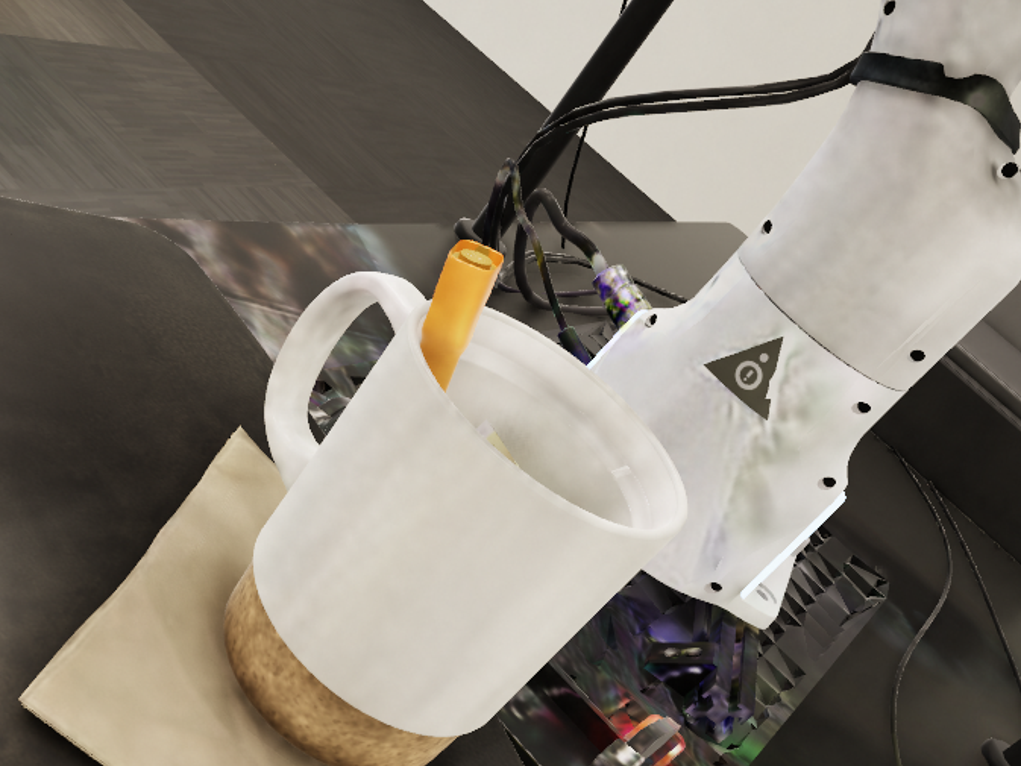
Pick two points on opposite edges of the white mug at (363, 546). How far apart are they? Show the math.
True span ≈ 13.3 cm
Edges: (233, 676), (564, 348)
Span in the image = √((564 - 233)² + (676 - 348)²) = 466 px
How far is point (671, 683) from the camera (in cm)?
63.9
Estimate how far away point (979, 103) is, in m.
0.528
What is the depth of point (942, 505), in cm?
119.2
